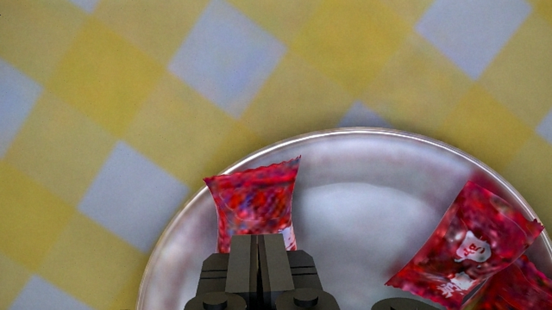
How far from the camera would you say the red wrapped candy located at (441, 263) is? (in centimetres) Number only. 18.7
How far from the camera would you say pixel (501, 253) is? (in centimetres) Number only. 18.2
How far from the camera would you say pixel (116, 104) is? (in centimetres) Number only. 18.6
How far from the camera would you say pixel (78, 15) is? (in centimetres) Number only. 17.9
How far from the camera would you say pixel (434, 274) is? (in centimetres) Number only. 19.0
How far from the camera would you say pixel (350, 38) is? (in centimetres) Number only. 18.3
